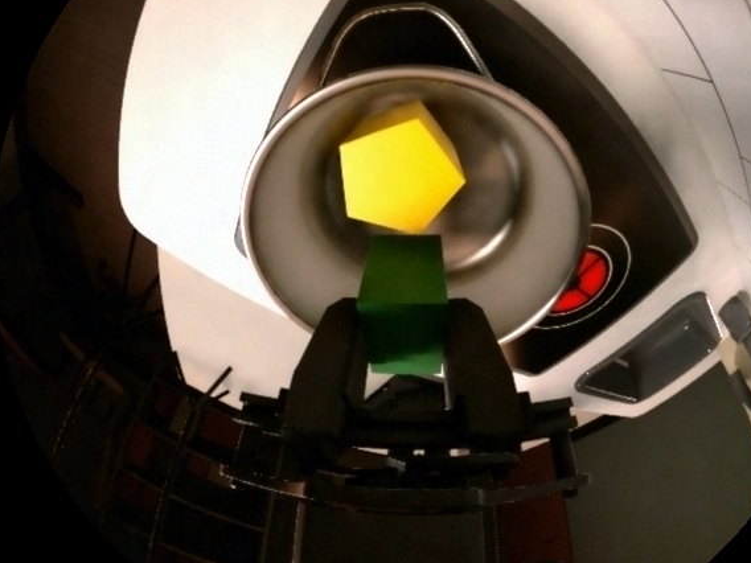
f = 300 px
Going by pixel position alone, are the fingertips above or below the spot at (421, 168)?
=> below
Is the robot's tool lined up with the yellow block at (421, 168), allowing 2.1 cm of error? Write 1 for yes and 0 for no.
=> 0
